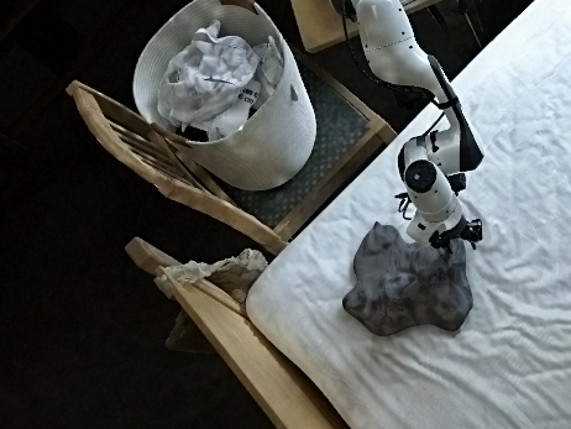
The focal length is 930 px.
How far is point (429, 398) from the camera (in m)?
2.127
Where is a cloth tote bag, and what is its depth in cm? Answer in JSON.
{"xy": [234, 278], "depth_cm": 236.9}
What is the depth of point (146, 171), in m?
2.105
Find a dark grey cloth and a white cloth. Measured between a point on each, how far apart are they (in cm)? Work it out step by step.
Dark grey cloth: at (440, 292), depth ≈ 215.4 cm
White cloth: at (204, 84), depth ≈ 218.8 cm
Offset across the image ≈ 73.9 cm
Depth offset = 218.8 - 215.4 = 3.4 cm
Total distance = √(offset across the image² + depth offset²) = √(73.9² + 3.4²) = 74.0 cm
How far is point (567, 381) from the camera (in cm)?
203.9
